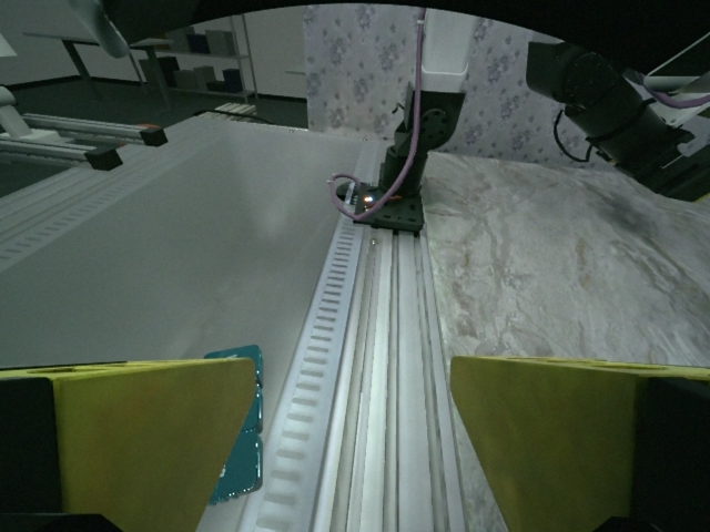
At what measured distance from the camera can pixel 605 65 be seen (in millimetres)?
268

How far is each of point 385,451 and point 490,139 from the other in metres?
0.711

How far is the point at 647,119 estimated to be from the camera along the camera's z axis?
30.8 centimetres

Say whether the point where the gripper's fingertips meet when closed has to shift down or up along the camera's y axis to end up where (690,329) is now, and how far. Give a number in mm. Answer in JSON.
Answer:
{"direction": "down", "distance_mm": 28}

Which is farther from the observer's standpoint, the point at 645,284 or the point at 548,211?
the point at 548,211

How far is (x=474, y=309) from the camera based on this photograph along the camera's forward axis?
0.265 metres

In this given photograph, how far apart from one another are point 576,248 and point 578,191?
0.228 meters

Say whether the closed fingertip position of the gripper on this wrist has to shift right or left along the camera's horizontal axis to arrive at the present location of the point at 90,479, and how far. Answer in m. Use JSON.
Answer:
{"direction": "left", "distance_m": 0.036}

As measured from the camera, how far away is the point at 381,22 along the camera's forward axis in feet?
1.682

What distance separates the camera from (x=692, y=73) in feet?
0.034

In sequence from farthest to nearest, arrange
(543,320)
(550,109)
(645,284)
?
1. (550,109)
2. (645,284)
3. (543,320)

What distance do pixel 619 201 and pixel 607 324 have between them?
37.0 centimetres

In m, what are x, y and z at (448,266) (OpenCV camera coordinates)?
(0.116, 0.001, 0.312)

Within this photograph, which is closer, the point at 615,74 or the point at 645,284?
the point at 615,74

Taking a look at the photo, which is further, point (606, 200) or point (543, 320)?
point (606, 200)

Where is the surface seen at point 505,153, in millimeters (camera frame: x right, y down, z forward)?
(385, -288, 648)

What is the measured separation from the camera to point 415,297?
0.274m

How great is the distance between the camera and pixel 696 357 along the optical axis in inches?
9.50

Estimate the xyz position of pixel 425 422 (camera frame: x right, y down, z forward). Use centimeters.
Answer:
(5.2, 11.6, 18.7)

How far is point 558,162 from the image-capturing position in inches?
25.43

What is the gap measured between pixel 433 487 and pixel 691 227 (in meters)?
0.610

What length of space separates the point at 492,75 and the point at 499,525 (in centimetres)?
72.3

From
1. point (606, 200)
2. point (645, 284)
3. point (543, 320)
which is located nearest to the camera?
point (543, 320)

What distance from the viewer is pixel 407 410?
0.192m

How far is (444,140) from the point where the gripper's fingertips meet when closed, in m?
0.339

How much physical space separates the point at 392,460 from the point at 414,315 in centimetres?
12.2

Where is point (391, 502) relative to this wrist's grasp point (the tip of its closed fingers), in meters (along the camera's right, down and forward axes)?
(0.024, 0.112, 0.071)
